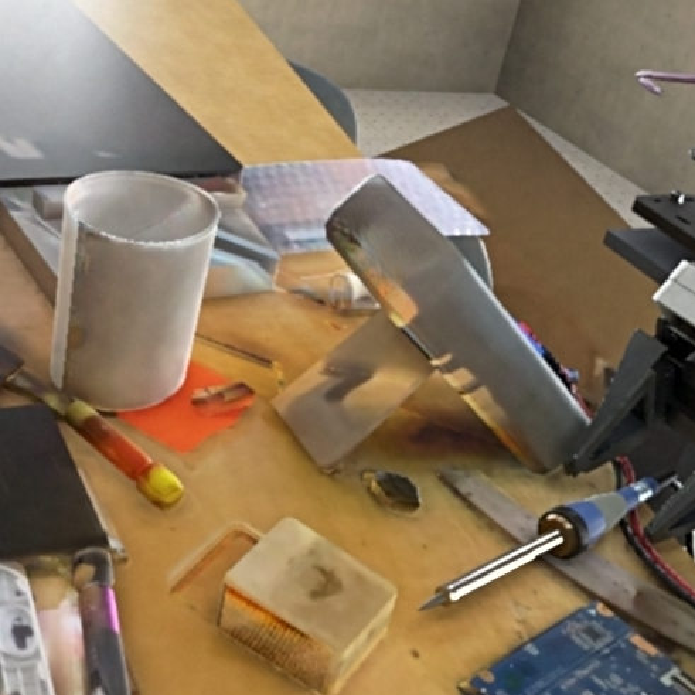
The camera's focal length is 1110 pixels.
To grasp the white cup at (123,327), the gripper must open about 7 cm.
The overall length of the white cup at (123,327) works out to 13 cm.
